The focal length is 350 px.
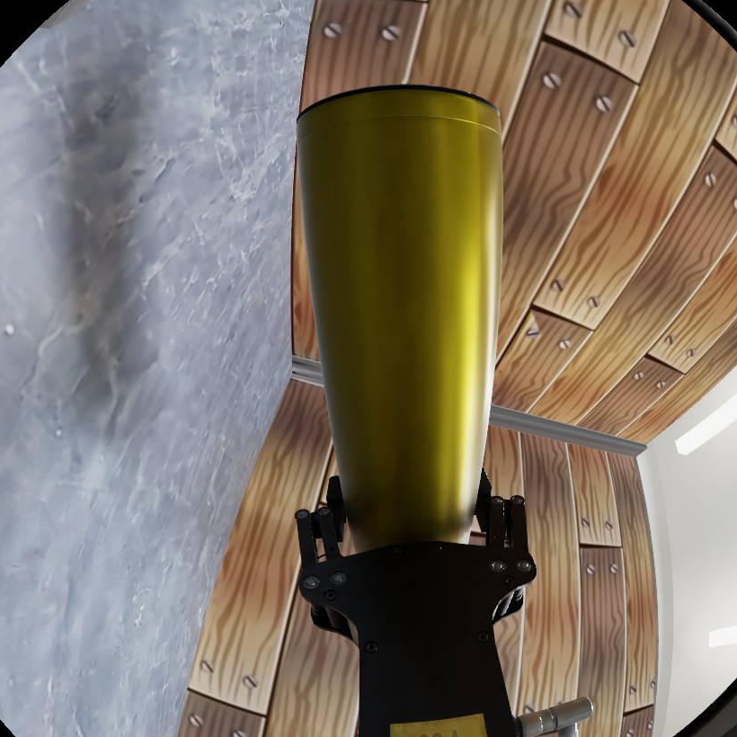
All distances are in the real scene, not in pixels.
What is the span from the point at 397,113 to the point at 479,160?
2.5 centimetres

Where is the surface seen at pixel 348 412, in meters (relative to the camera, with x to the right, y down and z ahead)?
(-0.007, 0.014, 0.114)

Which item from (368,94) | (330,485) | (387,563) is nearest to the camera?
(368,94)

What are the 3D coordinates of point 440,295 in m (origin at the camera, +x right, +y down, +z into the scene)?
(0.019, -0.019, 0.089)

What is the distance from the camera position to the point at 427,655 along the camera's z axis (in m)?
0.08

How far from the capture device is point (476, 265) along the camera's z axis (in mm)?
89

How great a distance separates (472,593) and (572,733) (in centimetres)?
6.5

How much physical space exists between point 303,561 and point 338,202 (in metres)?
0.13

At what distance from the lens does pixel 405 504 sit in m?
0.12

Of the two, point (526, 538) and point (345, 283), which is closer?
point (345, 283)

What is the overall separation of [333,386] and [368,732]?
0.11 m

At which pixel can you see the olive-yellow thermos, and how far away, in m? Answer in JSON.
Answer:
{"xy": [411, 260], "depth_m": 0.084}

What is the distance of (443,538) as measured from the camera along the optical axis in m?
0.13

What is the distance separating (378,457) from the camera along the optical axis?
114 mm

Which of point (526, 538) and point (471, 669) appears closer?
point (471, 669)

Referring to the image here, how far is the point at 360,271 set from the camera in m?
0.09

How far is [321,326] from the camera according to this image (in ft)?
0.36

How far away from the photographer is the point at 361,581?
109 mm
